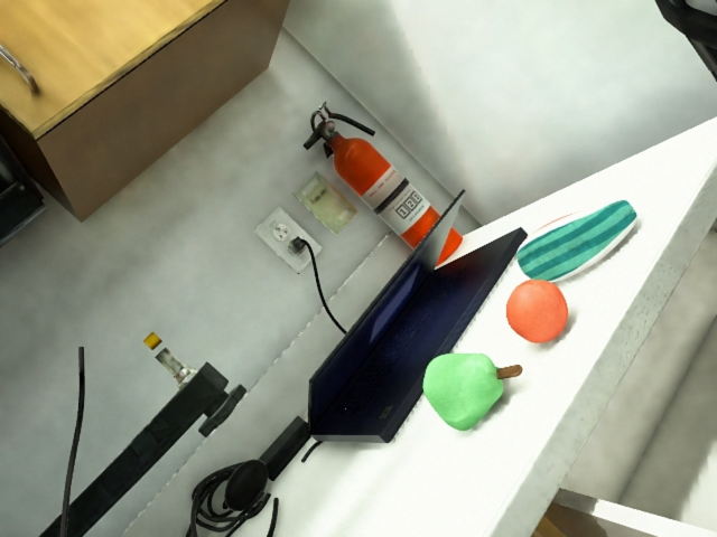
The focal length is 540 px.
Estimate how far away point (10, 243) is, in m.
0.856
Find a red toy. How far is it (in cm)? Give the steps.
Pixel: (541, 322)
Edges: (537, 279), (537, 343)
Apparent size = 343 − 279 = 64 px
Physical size ≈ 5.5 cm
Depth = focal length × physical size ÷ apparent size = 540 × 5.5 ÷ 64 = 46.4 cm
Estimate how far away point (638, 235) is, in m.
0.504
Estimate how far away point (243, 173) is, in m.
1.003
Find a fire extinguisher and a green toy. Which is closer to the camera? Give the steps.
Fire extinguisher: pixel (366, 182), depth ≈ 97.8 cm
Green toy: pixel (455, 382), depth ≈ 45.5 cm
Compare the depths: 45.5 < 97.8
Answer: green toy
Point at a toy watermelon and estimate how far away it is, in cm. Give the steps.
Pixel: (590, 236)
Edges: (521, 269), (636, 211)
Apparent size = √((636 − 521)² + (269 − 211)²) = 129 px
Physical size ≈ 12.2 cm
Depth = focal length × physical size ÷ apparent size = 540 × 12.2 ÷ 129 = 51.1 cm
